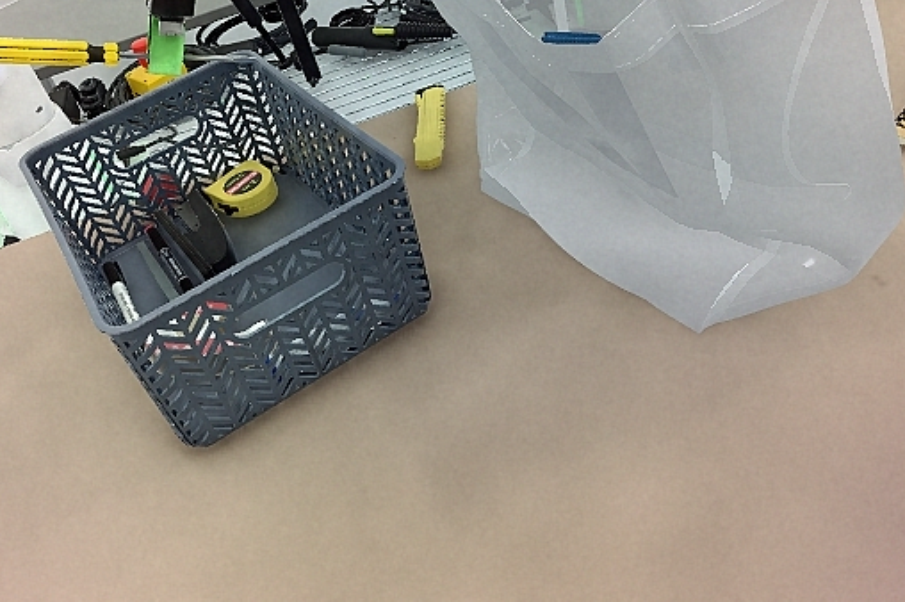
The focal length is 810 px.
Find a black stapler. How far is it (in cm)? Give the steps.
Location: (214, 257)
Endpoints: (175, 249), (221, 222)
Size in pixels = sqrt((221 - 175)^2 + (249 - 222)^2) = 53 px
Actual size ≈ 4.5 cm
Distance = focal length * actual size / size in pixels = 810 * 4.5 / 53 = 68.8 cm
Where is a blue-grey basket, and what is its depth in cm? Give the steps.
Location: (321, 241)
Endpoints: (89, 312), (400, 157)
Size in pixels = sqrt((400 - 89)^2 + (312 - 157)^2) = 347 px
Actual size ≈ 21.9 cm
Distance = focal length * actual size / size in pixels = 810 * 21.9 / 347 = 51.1 cm
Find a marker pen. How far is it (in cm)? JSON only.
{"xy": [125, 305], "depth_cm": 66.7}
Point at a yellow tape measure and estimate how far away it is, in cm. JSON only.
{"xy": [260, 191], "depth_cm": 73.3}
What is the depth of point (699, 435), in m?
0.46
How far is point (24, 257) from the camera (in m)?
0.80
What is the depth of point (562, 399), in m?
0.51
